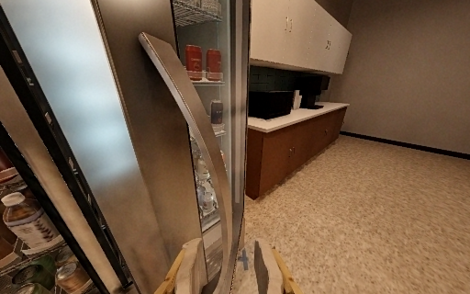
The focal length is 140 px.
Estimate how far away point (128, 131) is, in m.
0.08
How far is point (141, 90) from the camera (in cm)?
8.1
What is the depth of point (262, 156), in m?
1.45
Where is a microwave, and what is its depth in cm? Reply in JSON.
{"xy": [282, 104], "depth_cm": 173.2}
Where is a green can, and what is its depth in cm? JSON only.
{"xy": [29, 275], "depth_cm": 48.4}
